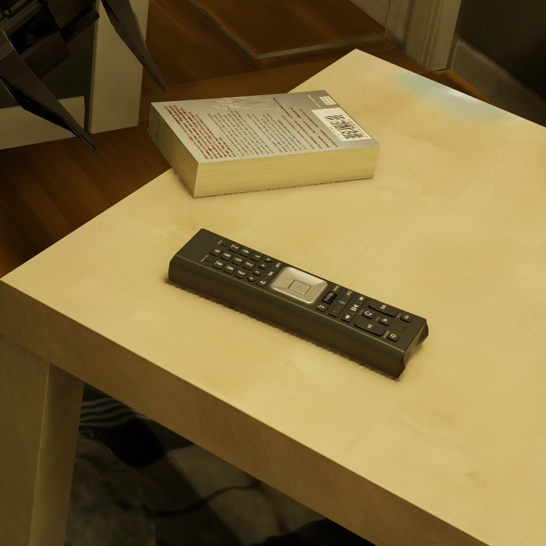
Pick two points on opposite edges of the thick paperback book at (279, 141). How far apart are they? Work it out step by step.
True span ~ 18.2 cm
Edge pixels: (160, 150), (371, 135)
Span in pixels = sqrt((371 - 160)**2 + (150 - 135)**2) = 212 px
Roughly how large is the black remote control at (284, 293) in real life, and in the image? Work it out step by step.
True span ~ 18.8 cm
Edge pixels: (179, 249), (416, 350)
Span in pixels = sqrt((416 - 179)**2 + (350 - 249)**2) = 258 px
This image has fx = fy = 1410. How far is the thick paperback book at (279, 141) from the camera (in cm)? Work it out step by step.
Depth = focal length * true span / span in pixels = 1410 * 18.2 / 212 = 121.0 cm
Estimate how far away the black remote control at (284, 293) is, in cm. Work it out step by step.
Depth = focal length * true span / span in pixels = 1410 * 18.8 / 258 = 102.7 cm
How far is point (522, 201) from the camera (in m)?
1.23
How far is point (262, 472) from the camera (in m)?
0.95
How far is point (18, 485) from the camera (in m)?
1.11
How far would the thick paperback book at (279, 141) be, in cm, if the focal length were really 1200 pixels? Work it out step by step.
Depth = focal length * true span / span in pixels = 1200 * 18.2 / 212 = 103.0 cm
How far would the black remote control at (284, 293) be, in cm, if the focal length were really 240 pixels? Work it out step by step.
Depth = focal length * true span / span in pixels = 240 * 18.8 / 258 = 17.5 cm
